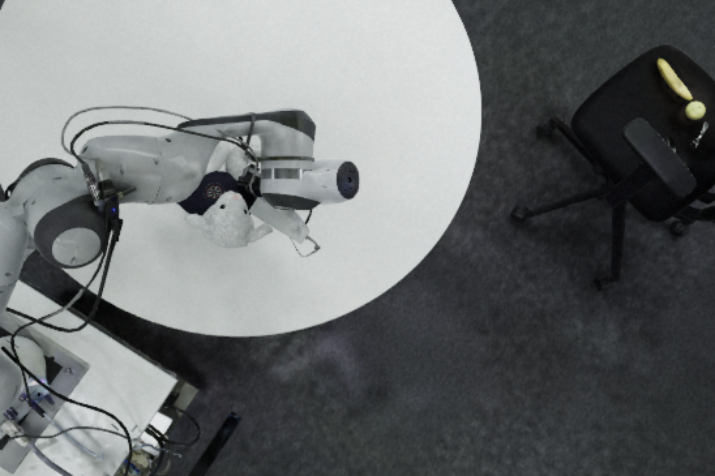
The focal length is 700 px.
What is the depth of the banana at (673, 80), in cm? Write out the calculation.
True size ~ 15.0 cm
Edges: (657, 60), (688, 100)
Apparent size = sqrt((688 - 657)**2 + (100 - 60)**2) = 51 px
Distance from the camera = focal length * true size / apparent size = 700 * 15.0 / 51 = 205.9 cm
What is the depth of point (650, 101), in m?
2.090
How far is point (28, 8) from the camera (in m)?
1.665
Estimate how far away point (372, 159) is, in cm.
171.9
